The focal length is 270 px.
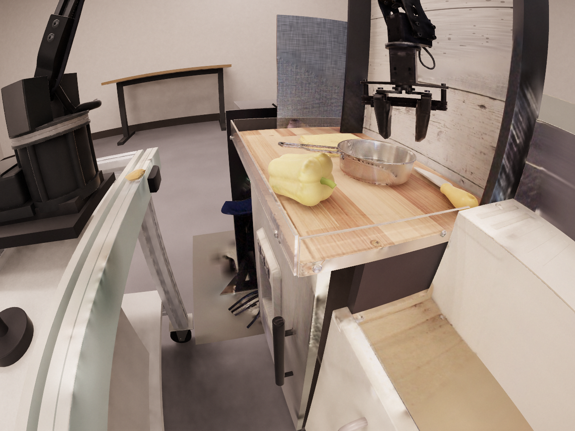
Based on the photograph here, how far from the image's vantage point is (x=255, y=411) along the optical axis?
511mm

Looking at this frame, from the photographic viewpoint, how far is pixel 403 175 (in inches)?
11.44

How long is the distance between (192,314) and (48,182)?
1.824 ft

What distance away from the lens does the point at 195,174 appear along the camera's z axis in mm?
1726

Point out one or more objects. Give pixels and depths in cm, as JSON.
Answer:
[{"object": "knife", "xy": [466, 200], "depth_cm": 23.2}, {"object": "yellow bell pepper", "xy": [307, 179], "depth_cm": 22.7}, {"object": "dark blue cloth", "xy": [241, 205], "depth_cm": 78.4}, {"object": "silver metal pot", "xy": [365, 166], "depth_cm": 28.7}]

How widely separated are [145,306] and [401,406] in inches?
22.25

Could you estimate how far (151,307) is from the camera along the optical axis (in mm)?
540

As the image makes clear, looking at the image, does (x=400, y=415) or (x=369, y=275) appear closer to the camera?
(x=400, y=415)

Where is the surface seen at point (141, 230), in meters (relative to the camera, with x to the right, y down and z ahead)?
(-0.275, 0.029, 0.463)

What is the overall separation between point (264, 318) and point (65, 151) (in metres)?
0.56

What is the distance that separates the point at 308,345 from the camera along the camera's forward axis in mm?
262

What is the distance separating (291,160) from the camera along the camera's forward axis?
0.790ft

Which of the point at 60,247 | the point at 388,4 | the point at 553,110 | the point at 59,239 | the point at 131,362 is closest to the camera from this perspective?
the point at 59,239

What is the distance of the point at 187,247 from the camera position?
1048mm

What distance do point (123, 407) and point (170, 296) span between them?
0.32 metres

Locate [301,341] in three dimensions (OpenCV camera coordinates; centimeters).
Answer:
(1.6, 14.6, 29.2)

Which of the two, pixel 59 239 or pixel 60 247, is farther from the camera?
pixel 60 247

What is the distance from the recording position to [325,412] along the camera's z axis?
0.30 meters
